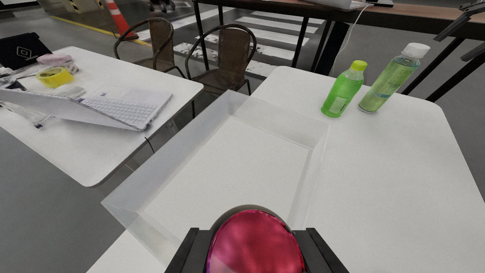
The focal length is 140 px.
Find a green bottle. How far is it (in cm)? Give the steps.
Pixel: (349, 79)
Edges: (332, 85), (352, 98)
Size in pixels = sqrt((352 - 332)**2 + (98 - 85)**2) = 24 px
True size ~ 6.1 cm
Depth = focal length * true size / size in pixels = 140 * 6.1 / 24 = 35.6 cm
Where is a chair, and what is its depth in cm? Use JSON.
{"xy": [226, 79], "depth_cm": 131.9}
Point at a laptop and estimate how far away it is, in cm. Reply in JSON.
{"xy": [101, 110], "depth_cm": 60.0}
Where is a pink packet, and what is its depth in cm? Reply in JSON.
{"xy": [45, 59], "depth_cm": 84.9}
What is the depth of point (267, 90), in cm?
53.5
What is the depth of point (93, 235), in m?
0.90
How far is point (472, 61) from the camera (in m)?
0.69
